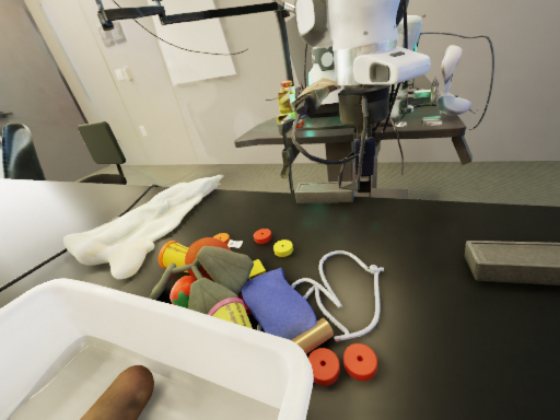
Operator: Given the spot at pixel <20, 242> and the brown plush toy at <131, 394>, return the one farther from the camera.
Robot: the spot at pixel <20, 242>
Operator: From the viewpoint of this shot, is the white curved gadget at <464, 105> under 31 centimetres away?
Robot: no
Operator: What's the range from the camera to the white cord at <327, 292> (centimeters)? Roughly is fine. Write numbers in words.
Robot: thirty-six centimetres
Operator: Looking at this photo, what's the depth of the grey block at <321, 191> (centimeters)? Roughly is fine. Write numbers in words.
Robot: fifty-seven centimetres
Operator: Given the white cloth at <149, 223> and the chair at <16, 162>, return the one closer to the camera.
Robot: the white cloth
Operator: how far away is the spot at pixel <351, 388> from the camera in this shot
Report lengths in centimeters. Roughly is fine. Write numbers in words.
Robot: twenty-six centimetres
Operator: Depth to the spot at pixel <493, 286>, please. Report lengths in centimeters. Roughly is fine. Write numbers in words.
Robot: thirty-three centimetres
